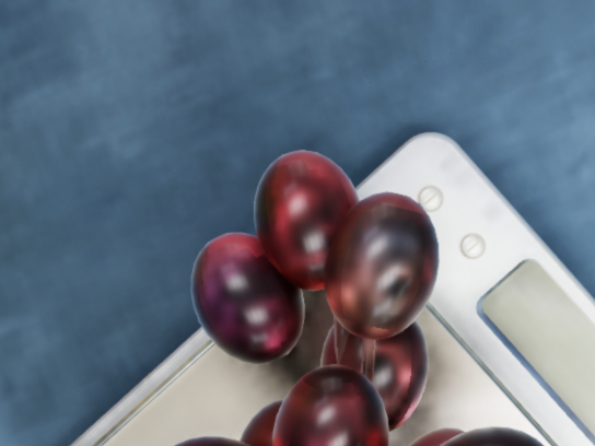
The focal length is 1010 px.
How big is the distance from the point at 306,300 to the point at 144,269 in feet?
0.12

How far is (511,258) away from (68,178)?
0.09 meters

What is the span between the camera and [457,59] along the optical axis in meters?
0.20

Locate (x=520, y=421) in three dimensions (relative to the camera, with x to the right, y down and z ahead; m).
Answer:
(0.041, 0.037, 0.187)

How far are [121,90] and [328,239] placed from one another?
6.8 centimetres

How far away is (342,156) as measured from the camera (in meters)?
0.20

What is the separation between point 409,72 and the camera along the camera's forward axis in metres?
0.20

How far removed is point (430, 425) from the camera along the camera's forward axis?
7.35 inches

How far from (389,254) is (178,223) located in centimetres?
6.6

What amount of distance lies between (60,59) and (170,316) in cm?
5.5

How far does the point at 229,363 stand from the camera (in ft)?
0.61

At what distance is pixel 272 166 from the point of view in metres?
0.16

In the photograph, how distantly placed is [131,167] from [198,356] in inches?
1.64

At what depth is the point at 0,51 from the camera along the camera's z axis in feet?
0.66

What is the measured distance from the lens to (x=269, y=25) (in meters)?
0.20

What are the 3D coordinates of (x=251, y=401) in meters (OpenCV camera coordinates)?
(-0.009, 0.033, 0.186)

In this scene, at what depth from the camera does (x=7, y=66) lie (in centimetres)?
20.0

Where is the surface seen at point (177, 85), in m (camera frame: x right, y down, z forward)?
(-0.024, -0.027, 0.201)
